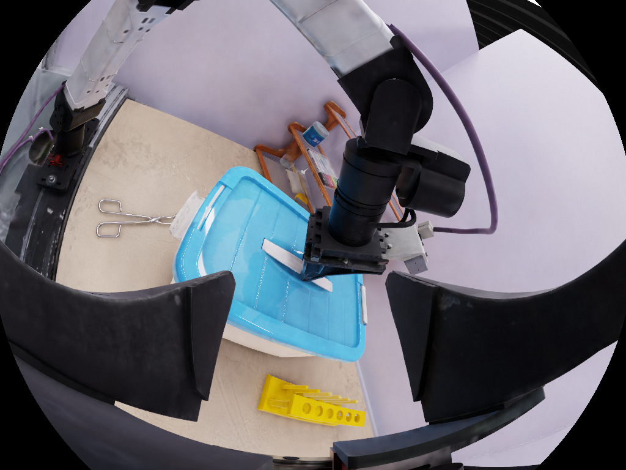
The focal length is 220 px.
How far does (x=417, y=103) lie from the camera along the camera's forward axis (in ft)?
0.41

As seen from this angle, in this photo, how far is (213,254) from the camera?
0.23 metres

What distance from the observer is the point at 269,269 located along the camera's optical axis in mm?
281

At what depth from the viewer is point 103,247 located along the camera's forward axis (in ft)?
0.82

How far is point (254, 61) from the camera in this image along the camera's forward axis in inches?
18.04

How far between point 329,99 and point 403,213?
441mm

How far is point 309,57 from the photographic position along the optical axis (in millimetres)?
486

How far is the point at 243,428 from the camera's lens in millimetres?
280

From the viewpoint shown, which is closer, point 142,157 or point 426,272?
point 142,157

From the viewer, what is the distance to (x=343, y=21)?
101 mm

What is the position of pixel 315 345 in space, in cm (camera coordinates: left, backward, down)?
(-0.4, -26.5, 14.3)

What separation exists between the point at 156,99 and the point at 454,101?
28.02 inches

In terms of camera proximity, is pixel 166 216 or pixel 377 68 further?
pixel 166 216

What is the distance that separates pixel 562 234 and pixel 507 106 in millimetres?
406

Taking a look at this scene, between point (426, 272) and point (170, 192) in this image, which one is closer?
point (170, 192)

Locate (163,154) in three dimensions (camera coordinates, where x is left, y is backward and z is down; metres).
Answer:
(0.351, -0.417, -0.189)

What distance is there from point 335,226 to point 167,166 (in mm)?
426
